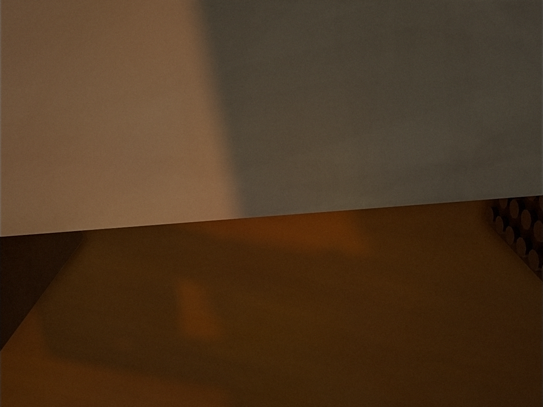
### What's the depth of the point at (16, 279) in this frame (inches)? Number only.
2.7

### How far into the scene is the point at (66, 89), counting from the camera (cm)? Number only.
2.6

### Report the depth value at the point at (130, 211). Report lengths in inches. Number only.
1.2

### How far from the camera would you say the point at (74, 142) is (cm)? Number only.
2.7

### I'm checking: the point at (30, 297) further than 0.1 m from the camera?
no

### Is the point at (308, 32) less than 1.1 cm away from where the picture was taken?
no

